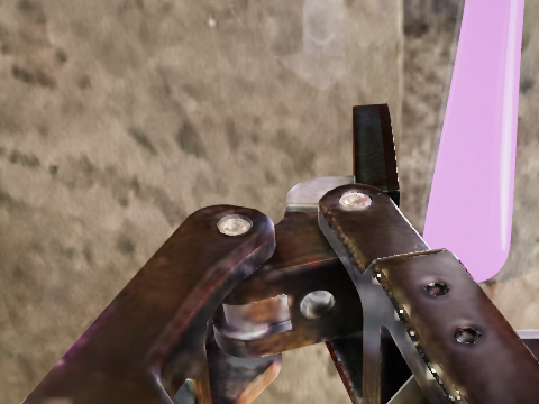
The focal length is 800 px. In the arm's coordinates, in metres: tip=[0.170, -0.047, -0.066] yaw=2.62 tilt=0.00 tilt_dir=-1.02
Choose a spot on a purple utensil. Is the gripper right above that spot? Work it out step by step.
Purple utensil: at (469, 232)
Spot straight below the gripper: (471, 110)
Offset right in the image ≈ 0.002 m
Offset up in the image ≈ -0.033 m
Image right, in the arm's axes = (cos(yaw), sin(yaw)) = (cos(2.62), sin(2.62)) = (-0.867, 0.498)
Image up, in the arm's axes = (-sin(yaw), cos(yaw)) = (-0.498, -0.867)
Move = offset right * image right + offset up * image up = 0.002 * (-0.867, 0.498) + (-0.033) * (-0.498, -0.867) = (0.015, 0.030) m
Target = tip + move = (0.170, -0.047) + (0.015, 0.030) = (0.185, -0.017) m
Length of the move = sqrt(0.015^2 + 0.030^2) = 0.034 m
Lined up (within 0.02 m)? 0.034 >= 0.02, so no
